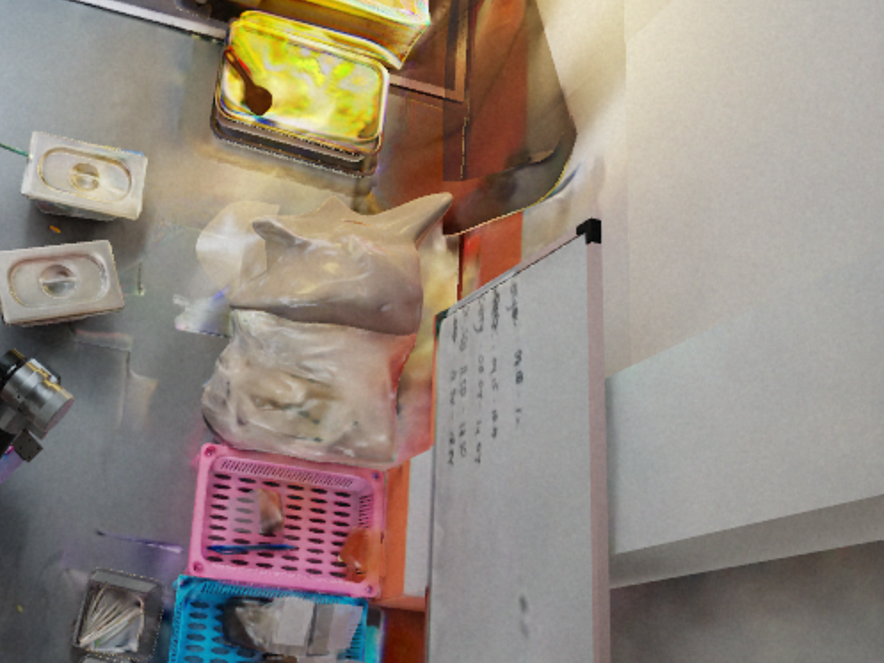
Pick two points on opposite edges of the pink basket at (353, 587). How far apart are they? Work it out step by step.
Physical size ~ 30.0 cm
Edges: (194, 508), (382, 532)
Size in pixels = sqrt((382 - 194)**2 + (532 - 508)**2) = 190 px
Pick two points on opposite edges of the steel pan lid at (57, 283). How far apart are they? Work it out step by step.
Physical size ~ 11.1 cm
Edges: (52, 245), (62, 316)
Size in pixels = sqrt((62 - 52)**2 + (316 - 245)**2) = 72 px
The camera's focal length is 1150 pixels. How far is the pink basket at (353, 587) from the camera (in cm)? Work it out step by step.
Depth = focal length * physical size / size in pixels = 1150 * 30.0 / 190 = 181.6 cm
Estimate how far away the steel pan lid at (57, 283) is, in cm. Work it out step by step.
Depth = focal length * physical size / size in pixels = 1150 * 11.1 / 72 = 177.3 cm
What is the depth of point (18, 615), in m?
1.64
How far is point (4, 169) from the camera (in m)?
1.85
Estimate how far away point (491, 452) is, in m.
1.50
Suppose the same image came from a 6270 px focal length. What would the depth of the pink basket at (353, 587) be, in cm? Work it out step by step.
Depth = focal length * physical size / size in pixels = 6270 * 30.0 / 190 = 990.0 cm
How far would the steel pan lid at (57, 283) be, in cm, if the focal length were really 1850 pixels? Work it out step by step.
Depth = focal length * physical size / size in pixels = 1850 * 11.1 / 72 = 285.2 cm
